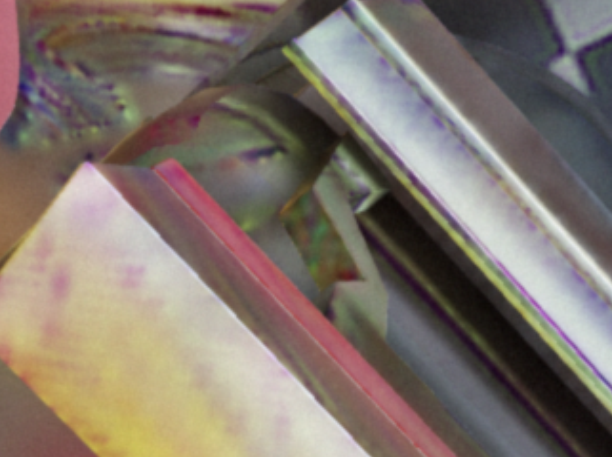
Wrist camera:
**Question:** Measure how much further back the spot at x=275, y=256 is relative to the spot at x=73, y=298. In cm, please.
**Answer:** ~15.6 cm

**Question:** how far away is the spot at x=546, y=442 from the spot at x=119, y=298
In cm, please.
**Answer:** ~24.1 cm

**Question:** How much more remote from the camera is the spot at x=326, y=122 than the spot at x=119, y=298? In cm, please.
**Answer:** ~24.0 cm

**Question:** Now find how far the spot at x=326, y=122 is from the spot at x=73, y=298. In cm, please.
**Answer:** ~25.6 cm

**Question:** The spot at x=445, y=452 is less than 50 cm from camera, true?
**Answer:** yep

